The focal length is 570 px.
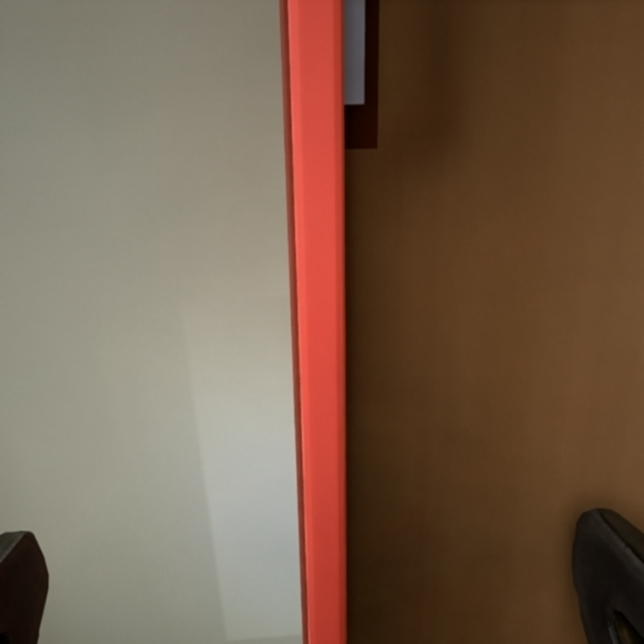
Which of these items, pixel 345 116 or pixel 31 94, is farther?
pixel 31 94

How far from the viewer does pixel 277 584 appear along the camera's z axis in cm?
142.7

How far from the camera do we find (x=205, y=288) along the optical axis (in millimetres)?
1010

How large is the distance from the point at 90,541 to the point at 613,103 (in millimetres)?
1443

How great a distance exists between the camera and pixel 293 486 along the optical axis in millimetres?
1265

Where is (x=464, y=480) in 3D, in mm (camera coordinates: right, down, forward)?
(25, 28, 101)

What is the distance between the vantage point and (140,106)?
0.85 meters

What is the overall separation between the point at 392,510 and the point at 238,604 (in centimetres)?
152.8

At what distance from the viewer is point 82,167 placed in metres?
0.89

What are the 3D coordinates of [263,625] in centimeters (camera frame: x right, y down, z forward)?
(-15.4, 80.1, 150.5)

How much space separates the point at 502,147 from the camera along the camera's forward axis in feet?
0.27

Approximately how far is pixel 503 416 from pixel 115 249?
3.127 ft

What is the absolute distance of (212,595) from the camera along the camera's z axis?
4.683 feet

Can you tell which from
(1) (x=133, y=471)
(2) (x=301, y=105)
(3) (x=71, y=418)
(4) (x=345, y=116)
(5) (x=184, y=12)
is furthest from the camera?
(1) (x=133, y=471)

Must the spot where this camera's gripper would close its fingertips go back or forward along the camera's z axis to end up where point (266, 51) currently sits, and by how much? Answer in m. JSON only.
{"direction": "forward", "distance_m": 0.731}

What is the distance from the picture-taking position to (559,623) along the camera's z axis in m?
0.11

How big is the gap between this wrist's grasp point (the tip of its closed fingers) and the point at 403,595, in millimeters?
24

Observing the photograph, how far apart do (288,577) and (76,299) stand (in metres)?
0.86

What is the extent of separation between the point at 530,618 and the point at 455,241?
0.08 meters

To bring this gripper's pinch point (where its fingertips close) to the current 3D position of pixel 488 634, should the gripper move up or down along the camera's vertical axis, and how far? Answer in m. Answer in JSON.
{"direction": "down", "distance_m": 0.023}

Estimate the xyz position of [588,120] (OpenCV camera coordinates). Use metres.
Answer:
(0.038, -0.029, 0.082)

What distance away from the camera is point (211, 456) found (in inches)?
47.36

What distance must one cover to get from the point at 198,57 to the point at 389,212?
84.9cm

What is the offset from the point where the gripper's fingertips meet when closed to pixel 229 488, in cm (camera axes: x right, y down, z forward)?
(-20.1, 32.7, 115.2)

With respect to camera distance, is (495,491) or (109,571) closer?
(495,491)

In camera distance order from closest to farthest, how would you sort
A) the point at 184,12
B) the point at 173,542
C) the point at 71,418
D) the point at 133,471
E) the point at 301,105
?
the point at 301,105
the point at 184,12
the point at 71,418
the point at 133,471
the point at 173,542

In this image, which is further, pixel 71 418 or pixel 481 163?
pixel 71 418
